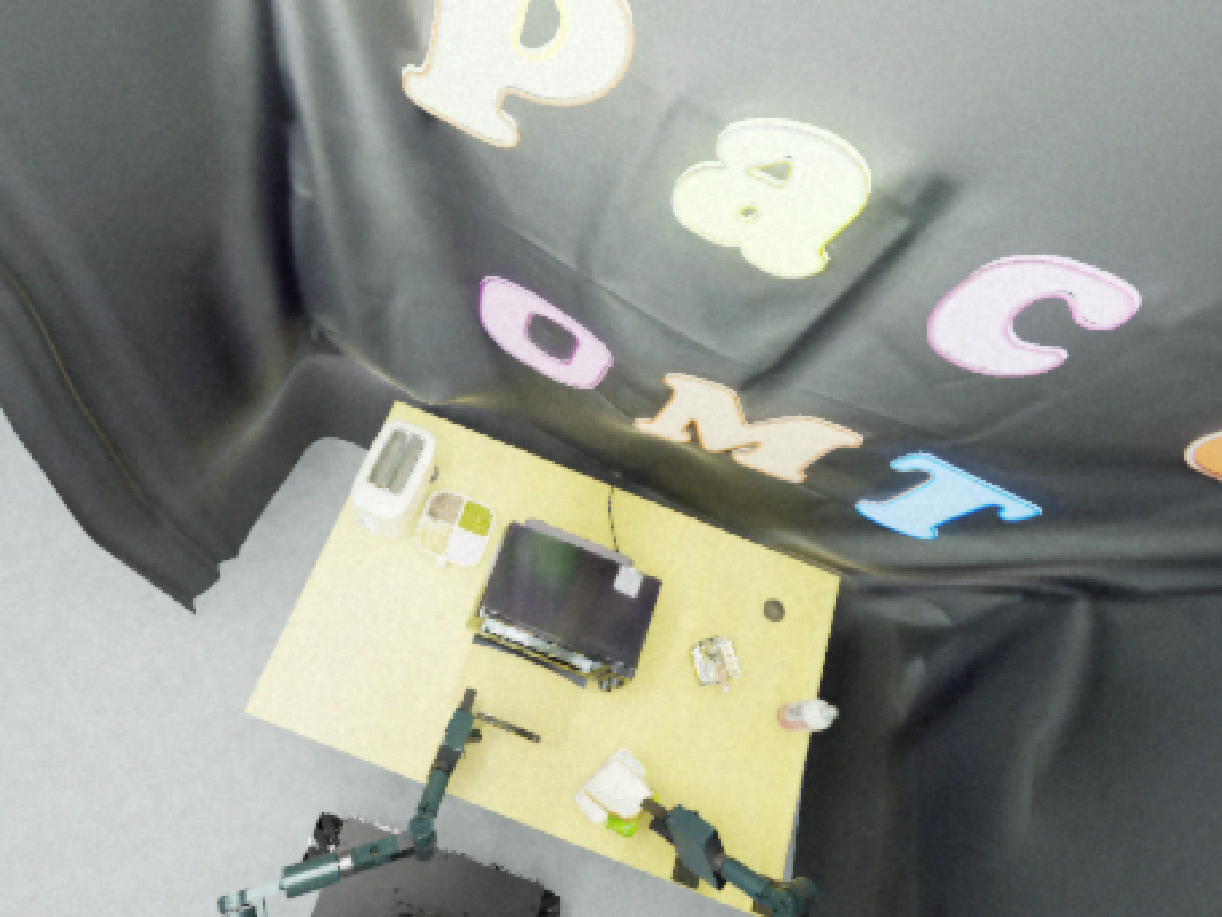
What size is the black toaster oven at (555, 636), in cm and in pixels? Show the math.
Actual size ~ 44.3 cm
Endpoints: (516, 734), (593, 541)
Size in pixels = sqrt((593 - 516)**2 + (734 - 541)**2) = 208 px
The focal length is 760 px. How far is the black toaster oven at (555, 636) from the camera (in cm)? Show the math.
Distance = focal length * actual size / size in pixels = 760 * 44.3 / 208 = 161.9 cm
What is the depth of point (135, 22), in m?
0.963
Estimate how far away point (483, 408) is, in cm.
190.9
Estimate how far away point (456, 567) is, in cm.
177.0
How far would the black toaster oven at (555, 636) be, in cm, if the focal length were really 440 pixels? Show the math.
Distance = focal length * actual size / size in pixels = 440 * 44.3 / 208 = 93.7 cm
